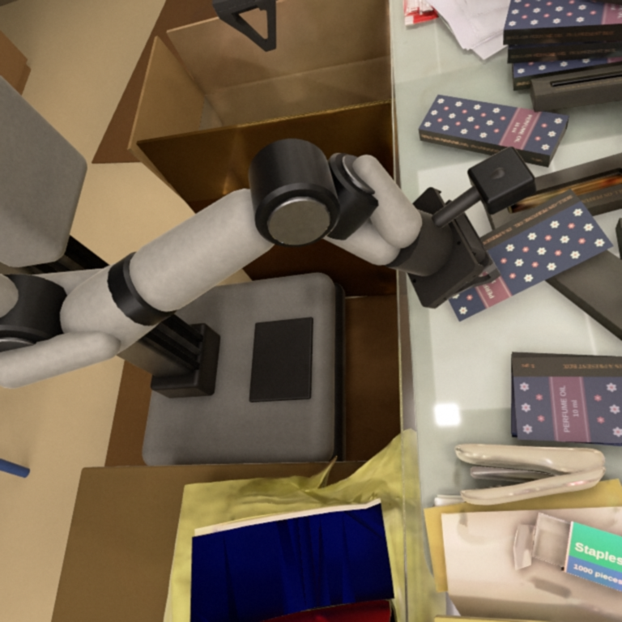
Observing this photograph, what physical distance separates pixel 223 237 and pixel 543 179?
1.272ft

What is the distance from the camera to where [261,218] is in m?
0.36

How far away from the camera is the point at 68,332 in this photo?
44.3cm

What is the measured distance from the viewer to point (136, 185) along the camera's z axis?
1.91 m

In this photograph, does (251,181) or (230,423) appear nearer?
(251,181)

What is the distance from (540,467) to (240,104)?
1.10m

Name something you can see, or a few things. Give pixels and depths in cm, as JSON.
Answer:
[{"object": "cream stapler", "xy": [586, 469], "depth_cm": 42.8}, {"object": "yellow envelope", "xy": [598, 498], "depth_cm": 44.2}, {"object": "blue floral box", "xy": [555, 231], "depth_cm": 52.5}]

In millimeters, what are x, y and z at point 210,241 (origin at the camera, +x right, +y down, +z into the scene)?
(-77, -53, 387)

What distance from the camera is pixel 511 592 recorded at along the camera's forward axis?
430mm

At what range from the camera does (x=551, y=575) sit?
0.43m

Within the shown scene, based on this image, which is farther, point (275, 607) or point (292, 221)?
point (275, 607)

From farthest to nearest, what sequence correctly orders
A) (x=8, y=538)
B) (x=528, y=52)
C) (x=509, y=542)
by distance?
(x=8, y=538) > (x=528, y=52) > (x=509, y=542)

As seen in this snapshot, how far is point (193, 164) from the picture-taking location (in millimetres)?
977

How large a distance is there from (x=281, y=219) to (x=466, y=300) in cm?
27.2

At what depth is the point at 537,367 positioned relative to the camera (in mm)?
487

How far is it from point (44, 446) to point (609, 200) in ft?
5.25

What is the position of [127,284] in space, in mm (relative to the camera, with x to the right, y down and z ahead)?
(-150, -22, 414)

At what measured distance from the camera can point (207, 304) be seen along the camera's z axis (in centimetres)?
131.9
